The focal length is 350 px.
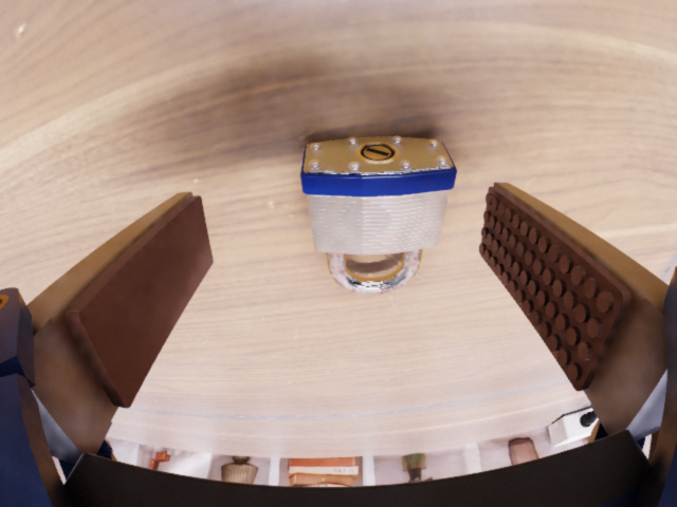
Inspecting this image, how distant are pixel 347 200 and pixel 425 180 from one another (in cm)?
2.6

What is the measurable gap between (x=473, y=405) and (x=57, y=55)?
1.474 ft

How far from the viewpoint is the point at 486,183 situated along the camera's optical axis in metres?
0.136

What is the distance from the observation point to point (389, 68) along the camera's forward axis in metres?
0.103

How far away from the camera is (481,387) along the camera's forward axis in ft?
1.012

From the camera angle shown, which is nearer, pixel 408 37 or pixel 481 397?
pixel 408 37

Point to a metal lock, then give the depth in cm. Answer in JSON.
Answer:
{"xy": [370, 202], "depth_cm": 11.1}

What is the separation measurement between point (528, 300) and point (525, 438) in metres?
0.628

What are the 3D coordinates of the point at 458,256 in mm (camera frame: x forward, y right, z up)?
(169, 61, -1)

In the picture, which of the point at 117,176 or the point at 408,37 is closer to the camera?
the point at 408,37

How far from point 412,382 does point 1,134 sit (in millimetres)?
340

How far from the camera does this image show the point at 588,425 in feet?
1.398

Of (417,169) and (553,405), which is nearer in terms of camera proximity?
(417,169)

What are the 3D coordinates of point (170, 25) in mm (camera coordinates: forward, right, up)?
(87, -55, 75)

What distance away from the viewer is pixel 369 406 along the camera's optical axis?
330 millimetres

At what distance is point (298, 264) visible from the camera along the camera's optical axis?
17.2 centimetres

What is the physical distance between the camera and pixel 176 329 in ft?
0.720

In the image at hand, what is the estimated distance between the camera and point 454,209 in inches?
5.79
